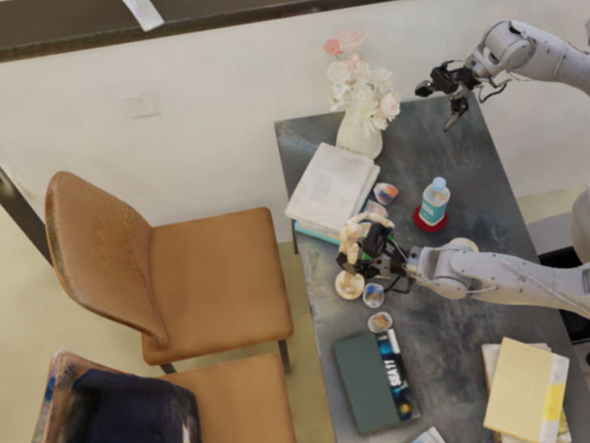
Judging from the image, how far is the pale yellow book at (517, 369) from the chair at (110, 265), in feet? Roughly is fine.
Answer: 3 feet
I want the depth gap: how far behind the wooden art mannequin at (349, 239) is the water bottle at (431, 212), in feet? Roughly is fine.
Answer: 1 foot
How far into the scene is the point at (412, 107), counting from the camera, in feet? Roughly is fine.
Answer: 6 feet
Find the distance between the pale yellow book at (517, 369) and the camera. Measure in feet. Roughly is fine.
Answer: 5 feet
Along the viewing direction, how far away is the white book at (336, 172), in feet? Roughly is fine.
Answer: 6 feet
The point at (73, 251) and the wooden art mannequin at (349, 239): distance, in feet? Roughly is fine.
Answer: 2 feet
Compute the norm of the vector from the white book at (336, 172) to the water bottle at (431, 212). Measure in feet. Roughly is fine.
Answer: 1 foot
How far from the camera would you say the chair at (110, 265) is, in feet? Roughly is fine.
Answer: 6 feet
